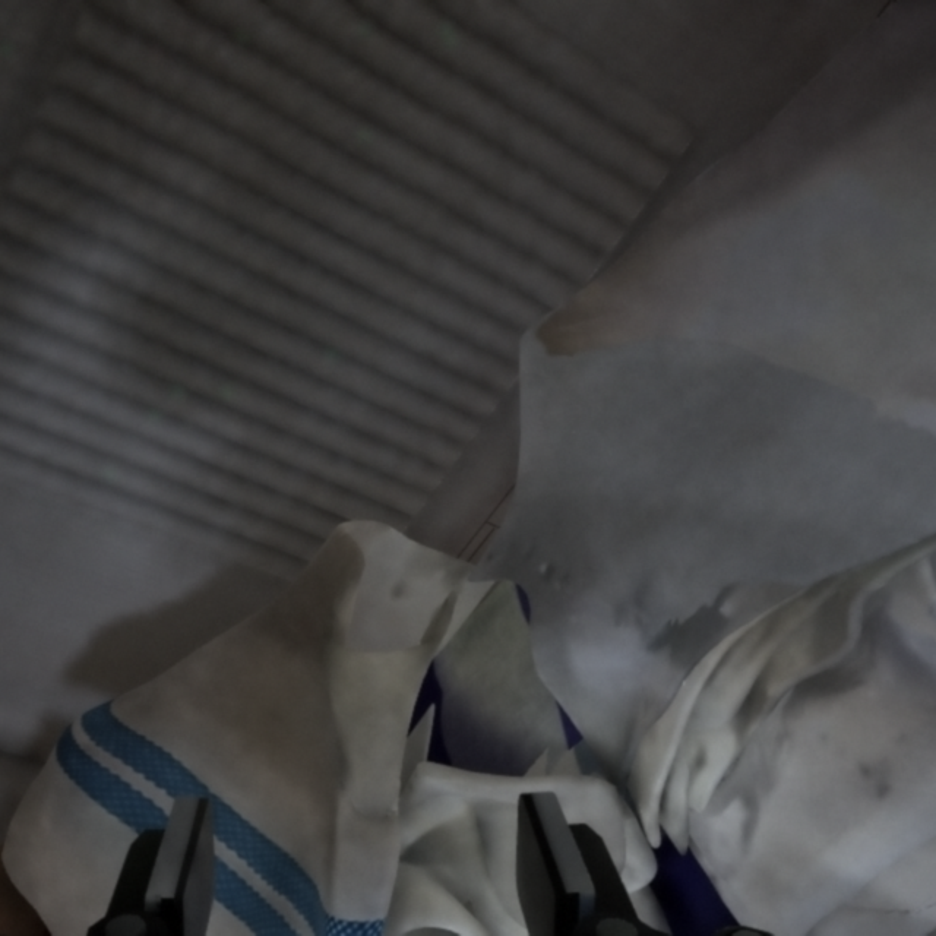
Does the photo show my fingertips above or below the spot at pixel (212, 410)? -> below
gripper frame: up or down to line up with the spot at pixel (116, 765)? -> down
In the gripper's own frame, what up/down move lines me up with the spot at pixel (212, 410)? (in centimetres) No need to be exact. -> up 6 cm
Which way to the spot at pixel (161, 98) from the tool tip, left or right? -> left
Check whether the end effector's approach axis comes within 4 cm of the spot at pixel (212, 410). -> no
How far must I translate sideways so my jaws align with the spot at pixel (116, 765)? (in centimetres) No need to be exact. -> left 8 cm
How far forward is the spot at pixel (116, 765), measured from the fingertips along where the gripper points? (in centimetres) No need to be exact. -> around 11 cm
